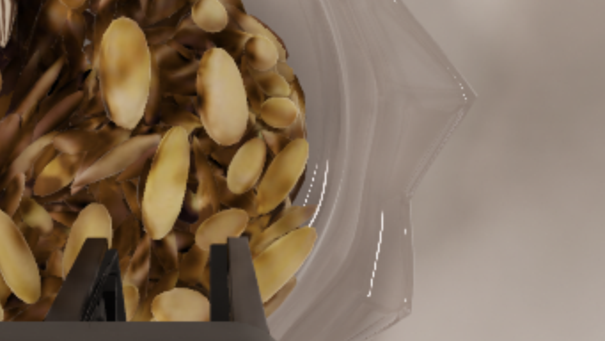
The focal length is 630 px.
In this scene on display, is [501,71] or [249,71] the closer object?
[249,71]

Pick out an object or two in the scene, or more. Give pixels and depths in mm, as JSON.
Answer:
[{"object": "golden-yellow oval seed", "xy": [123, 50], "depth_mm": 137}]

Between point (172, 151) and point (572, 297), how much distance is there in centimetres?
13.5

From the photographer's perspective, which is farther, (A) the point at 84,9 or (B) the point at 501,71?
(B) the point at 501,71

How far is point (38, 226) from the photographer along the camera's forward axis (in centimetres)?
15.3

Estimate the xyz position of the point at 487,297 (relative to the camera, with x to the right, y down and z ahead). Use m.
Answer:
(0.055, 0.038, 0.203)

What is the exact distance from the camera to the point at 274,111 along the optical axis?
0.498 ft

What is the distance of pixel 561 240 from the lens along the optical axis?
0.654 feet

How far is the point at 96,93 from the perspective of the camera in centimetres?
14.8

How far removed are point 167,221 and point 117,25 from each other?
47 millimetres

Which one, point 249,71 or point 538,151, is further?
point 538,151

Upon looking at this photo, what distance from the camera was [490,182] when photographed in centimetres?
18.9

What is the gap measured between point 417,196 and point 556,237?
0.143 ft

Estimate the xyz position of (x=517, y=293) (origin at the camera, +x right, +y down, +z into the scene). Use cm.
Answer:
(6.3, 3.7, 20.4)

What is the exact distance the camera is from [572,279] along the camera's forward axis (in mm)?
205

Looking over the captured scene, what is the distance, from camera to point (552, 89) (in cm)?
18.2

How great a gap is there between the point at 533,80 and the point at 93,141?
0.118 m

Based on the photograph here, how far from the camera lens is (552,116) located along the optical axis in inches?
7.27
